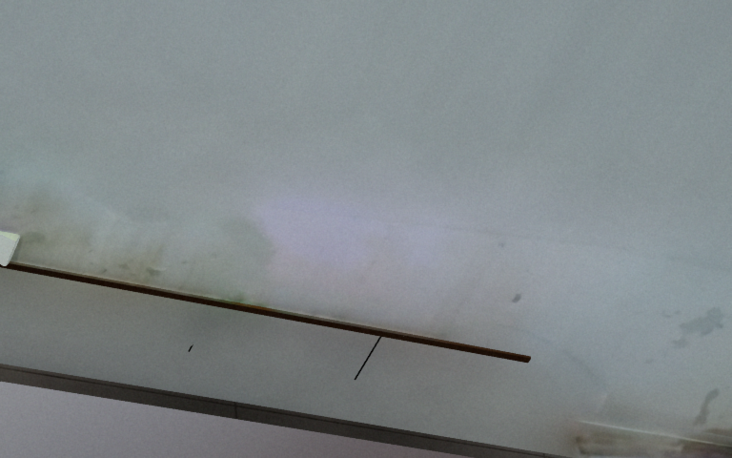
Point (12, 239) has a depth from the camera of 4.00 m.
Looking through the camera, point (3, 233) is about 4.00 m away.
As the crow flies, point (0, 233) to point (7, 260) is 0.07 m.
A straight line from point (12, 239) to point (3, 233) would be 0.02 m long.
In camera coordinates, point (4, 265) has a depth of 4.05 m.
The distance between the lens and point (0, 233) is 4.00 m.
